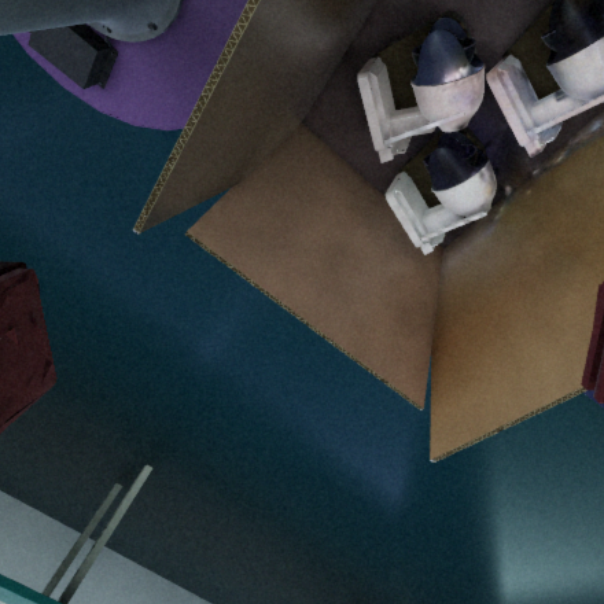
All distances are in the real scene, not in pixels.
Going straight from the point at (x=209, y=276) to the point at (x=293, y=335) covers 35 cm.
The distance separating the point at (x=268, y=398) and the point at (x=129, y=269) is roughly 75 cm.
With the point at (x=599, y=146) set to zero depth, the point at (x=120, y=181) sits at 74 cm.
As for the point at (x=268, y=398) and the point at (x=293, y=335), the farther away is the point at (x=268, y=398).
From where the picture was taken, the point at (x=80, y=240) is about 165 cm away.
From the lens, the point at (x=209, y=276) is about 156 cm away.
Seen from the camera, the point at (x=129, y=269) lies at a depth of 166 cm.
